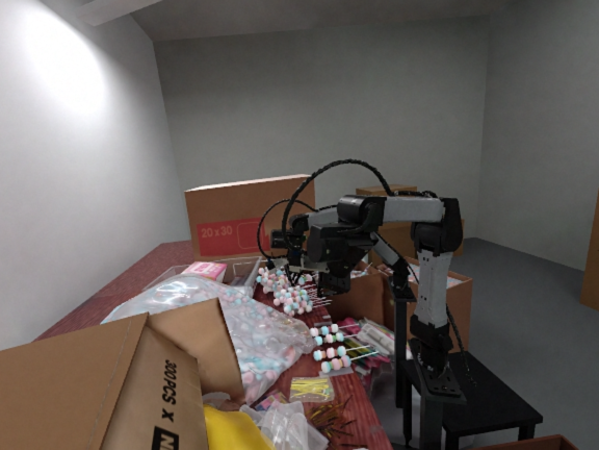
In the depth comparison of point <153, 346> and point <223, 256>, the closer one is point <153, 346>.
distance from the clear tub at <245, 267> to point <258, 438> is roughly 0.9 m
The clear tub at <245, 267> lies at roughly 1.4 m from the camera.
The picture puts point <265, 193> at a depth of 1.4 m.
